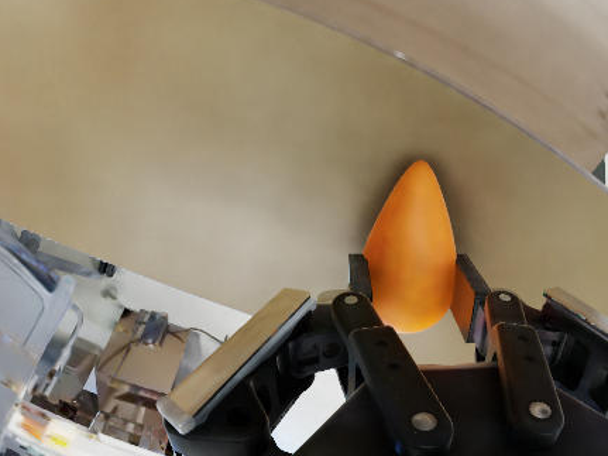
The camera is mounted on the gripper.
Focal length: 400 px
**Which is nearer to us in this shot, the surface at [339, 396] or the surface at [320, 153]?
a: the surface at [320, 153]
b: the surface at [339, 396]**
a

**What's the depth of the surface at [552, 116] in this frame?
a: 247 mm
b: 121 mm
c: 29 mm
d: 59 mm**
a

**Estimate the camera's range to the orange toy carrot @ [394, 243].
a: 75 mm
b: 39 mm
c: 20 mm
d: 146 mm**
d

